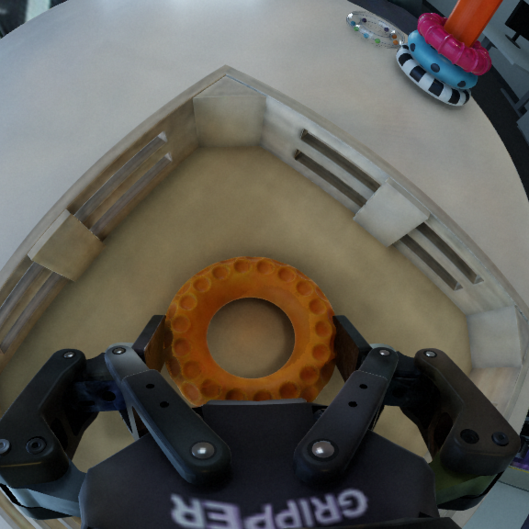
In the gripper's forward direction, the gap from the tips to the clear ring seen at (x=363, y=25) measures 16.5 cm.
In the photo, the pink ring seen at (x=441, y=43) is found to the right of the gripper.
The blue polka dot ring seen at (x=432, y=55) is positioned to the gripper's right.
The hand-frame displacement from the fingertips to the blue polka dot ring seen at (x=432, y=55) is 19.5 cm to the right, 23.6 cm up and 10.0 cm forward.
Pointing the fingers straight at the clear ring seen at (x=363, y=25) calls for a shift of 14.6 cm to the right and 30.0 cm up.
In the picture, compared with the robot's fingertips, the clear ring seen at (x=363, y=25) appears higher.
